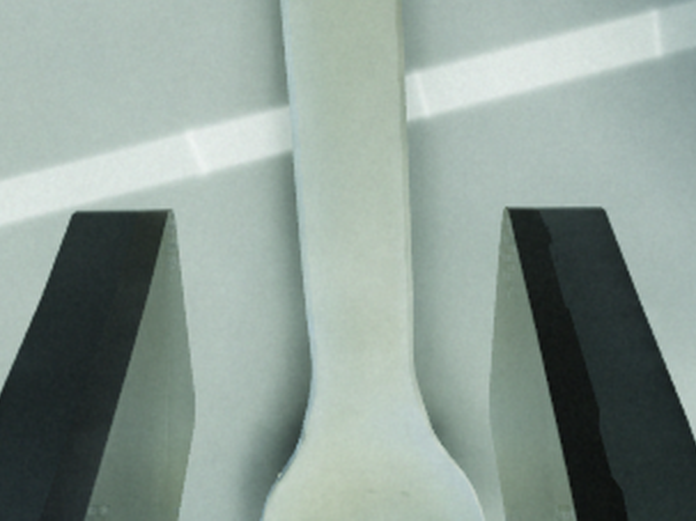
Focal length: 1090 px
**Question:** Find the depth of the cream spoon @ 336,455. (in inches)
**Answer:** 6.5 inches

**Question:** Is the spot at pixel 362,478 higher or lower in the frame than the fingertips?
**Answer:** lower

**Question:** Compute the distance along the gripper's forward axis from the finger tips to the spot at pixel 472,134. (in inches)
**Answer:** 2.1 inches

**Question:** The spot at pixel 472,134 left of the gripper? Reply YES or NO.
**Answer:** NO

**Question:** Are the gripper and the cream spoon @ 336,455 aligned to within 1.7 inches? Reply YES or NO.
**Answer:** NO

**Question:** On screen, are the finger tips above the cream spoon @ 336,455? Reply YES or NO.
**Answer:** YES

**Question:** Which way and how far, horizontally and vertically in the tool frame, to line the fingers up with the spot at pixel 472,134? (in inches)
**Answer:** right: 0.6 inches, down: 0.6 inches

